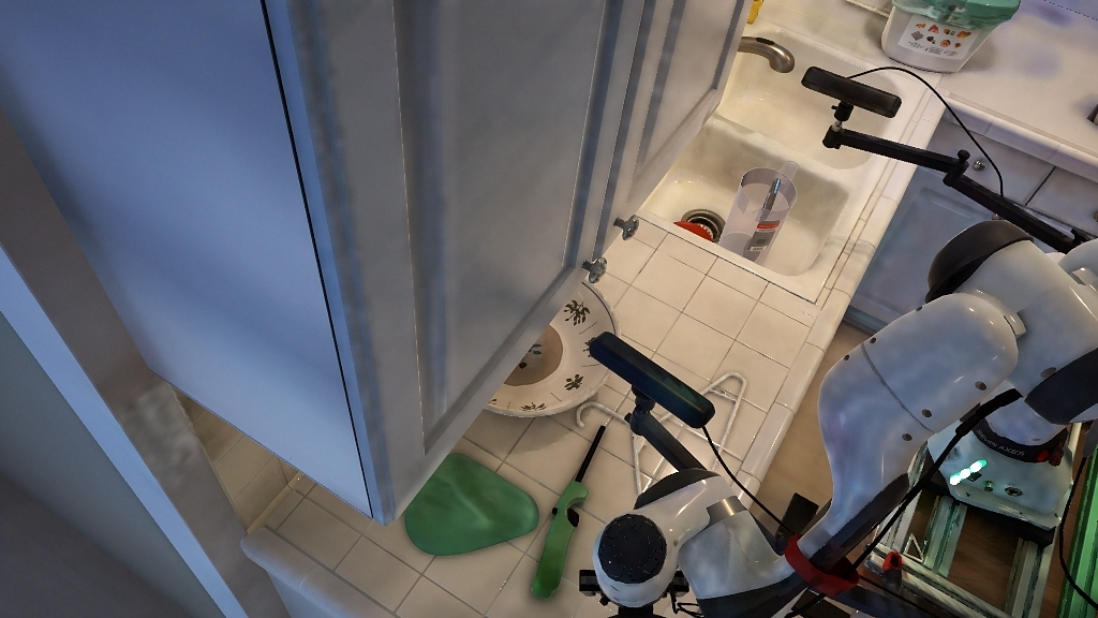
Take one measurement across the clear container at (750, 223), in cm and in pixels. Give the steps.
Real size ≈ 11.7 cm
Edge pixels: (736, 194), (786, 217)
Apparent size = √((786 − 736)² + (217 − 194)²) = 55 px
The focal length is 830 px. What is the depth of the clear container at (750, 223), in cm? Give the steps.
Distance = focal length × real size / apparent size = 830 × 11.7 / 55 = 176.6 cm
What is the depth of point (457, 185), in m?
0.550
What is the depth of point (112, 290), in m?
0.746
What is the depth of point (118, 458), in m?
1.030
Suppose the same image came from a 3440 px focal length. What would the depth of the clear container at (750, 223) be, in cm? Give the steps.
Distance = focal length × real size / apparent size = 3440 × 11.7 / 55 = 731.8 cm
